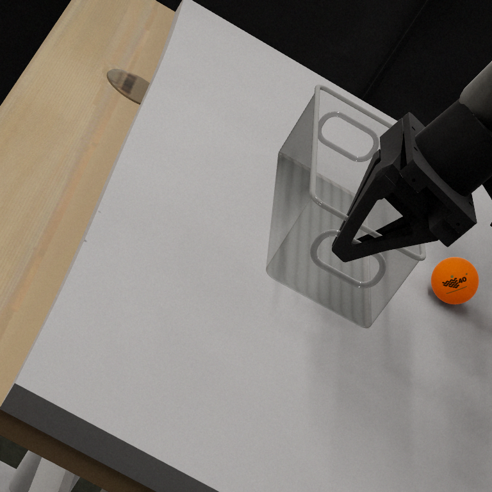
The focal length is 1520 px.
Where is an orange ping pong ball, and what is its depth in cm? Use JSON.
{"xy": [451, 282], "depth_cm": 127.8}
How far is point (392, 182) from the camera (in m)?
1.06
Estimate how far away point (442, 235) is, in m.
1.05
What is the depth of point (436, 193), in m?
1.03
